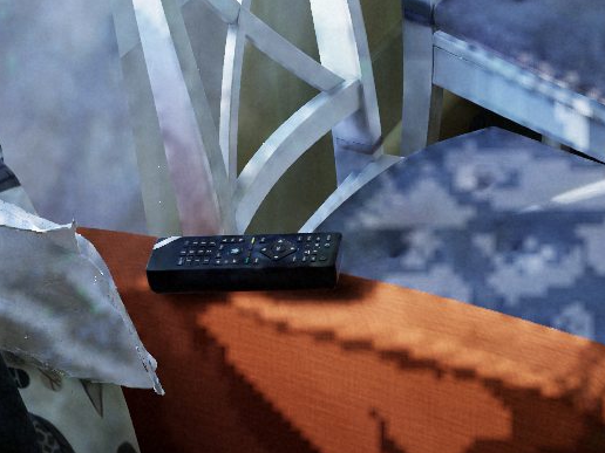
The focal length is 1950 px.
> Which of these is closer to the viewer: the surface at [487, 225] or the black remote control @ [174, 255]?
the black remote control @ [174, 255]
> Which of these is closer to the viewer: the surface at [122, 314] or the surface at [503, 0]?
the surface at [122, 314]
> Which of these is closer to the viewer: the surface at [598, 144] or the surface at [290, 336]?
the surface at [290, 336]
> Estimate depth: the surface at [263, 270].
about 1.60 m
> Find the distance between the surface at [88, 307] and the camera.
about 1.44 m
